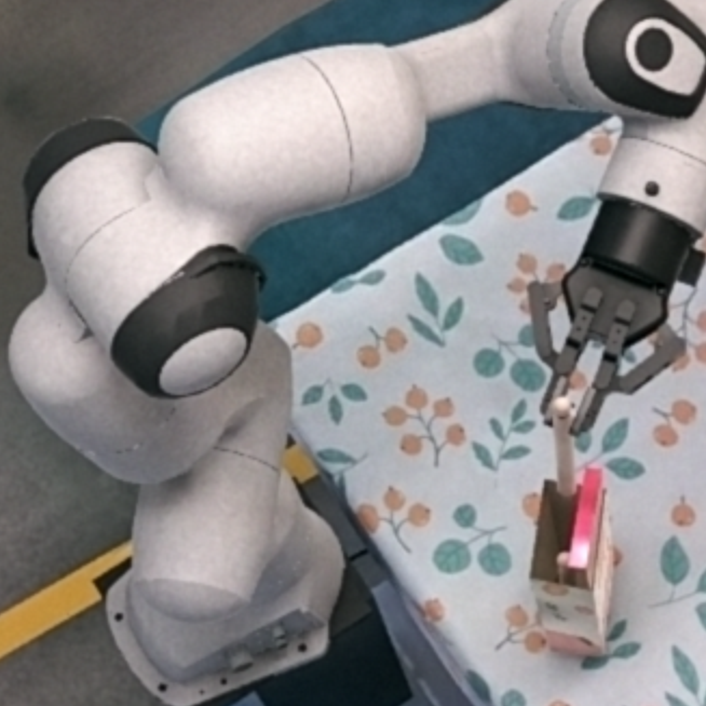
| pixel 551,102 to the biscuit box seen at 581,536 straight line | 0.37m |
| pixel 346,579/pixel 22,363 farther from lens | pixel 346,579 |
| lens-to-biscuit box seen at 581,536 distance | 2.16m |
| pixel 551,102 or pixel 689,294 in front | pixel 551,102 |
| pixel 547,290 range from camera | 2.01m |
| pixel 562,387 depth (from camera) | 1.99m |
